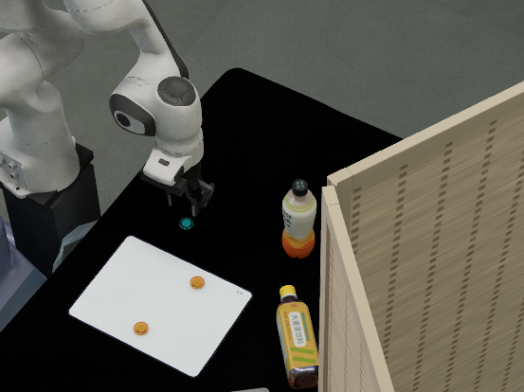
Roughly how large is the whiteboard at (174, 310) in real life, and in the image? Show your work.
Physical size ≈ 29.9 cm
Endpoints: (97, 271), (226, 337)
Size in pixels = √((226 − 97)² + (337 − 271)²) = 145 px
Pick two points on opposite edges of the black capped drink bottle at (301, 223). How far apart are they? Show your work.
Physical size ≈ 5.6 cm
Endpoints: (284, 223), (313, 223)
Size in pixels = 313 − 284 = 29 px
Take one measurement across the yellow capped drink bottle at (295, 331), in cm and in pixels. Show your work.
Physical size ≈ 19.2 cm
Endpoints: (288, 293), (307, 388)
Size in pixels = √((307 − 288)² + (388 − 293)²) = 97 px
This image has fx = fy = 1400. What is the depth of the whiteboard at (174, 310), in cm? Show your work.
Depth = focal length × physical size ÷ size in pixels = 1400 × 29.9 ÷ 145 = 288.7 cm
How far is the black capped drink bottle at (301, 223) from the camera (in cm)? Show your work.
Depth = focal length × physical size ÷ size in pixels = 1400 × 5.6 ÷ 29 = 270.3 cm
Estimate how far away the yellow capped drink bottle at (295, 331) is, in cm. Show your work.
Depth = focal length × physical size ÷ size in pixels = 1400 × 19.2 ÷ 97 = 277.1 cm
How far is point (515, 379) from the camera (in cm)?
245.7
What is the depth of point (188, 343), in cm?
267.7
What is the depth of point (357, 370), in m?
1.698
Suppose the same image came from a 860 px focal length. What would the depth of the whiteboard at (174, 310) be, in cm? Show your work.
Depth = focal length × physical size ÷ size in pixels = 860 × 29.9 ÷ 145 = 177.3 cm
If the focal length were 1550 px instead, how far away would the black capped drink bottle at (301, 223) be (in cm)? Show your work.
Depth = focal length × physical size ÷ size in pixels = 1550 × 5.6 ÷ 29 = 299.3 cm
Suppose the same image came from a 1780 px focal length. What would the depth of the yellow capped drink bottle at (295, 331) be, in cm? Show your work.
Depth = focal length × physical size ÷ size in pixels = 1780 × 19.2 ÷ 97 = 352.3 cm
